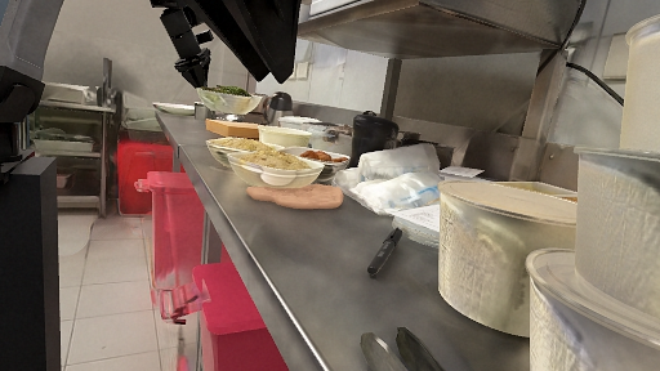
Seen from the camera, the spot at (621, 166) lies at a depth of 195 mm.
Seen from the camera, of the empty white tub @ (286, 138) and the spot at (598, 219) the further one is the empty white tub @ (286, 138).
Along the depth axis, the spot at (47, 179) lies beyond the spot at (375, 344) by 389 mm.
